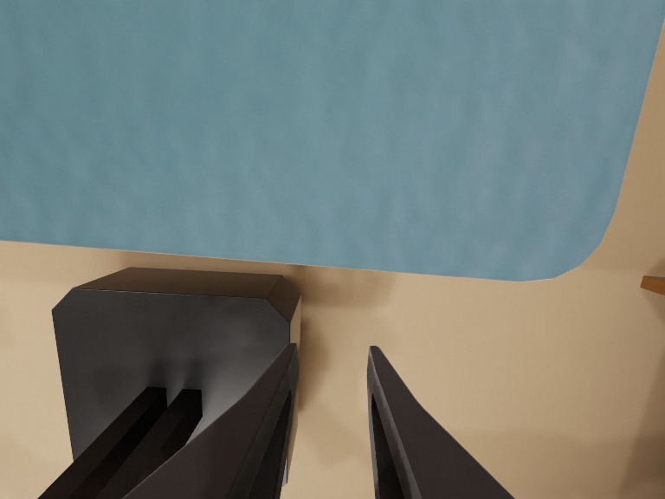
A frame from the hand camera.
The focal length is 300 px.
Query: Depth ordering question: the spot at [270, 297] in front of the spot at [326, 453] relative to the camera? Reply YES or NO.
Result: YES.
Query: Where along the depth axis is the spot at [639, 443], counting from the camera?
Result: ~106.0 cm.
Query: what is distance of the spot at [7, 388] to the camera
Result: ~108.2 cm.
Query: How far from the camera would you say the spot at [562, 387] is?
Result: ~102.6 cm.
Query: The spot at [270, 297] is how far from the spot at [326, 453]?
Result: ~72.7 cm.
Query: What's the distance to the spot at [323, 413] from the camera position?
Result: ~106.9 cm.
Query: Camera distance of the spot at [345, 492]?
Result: ~113.3 cm.
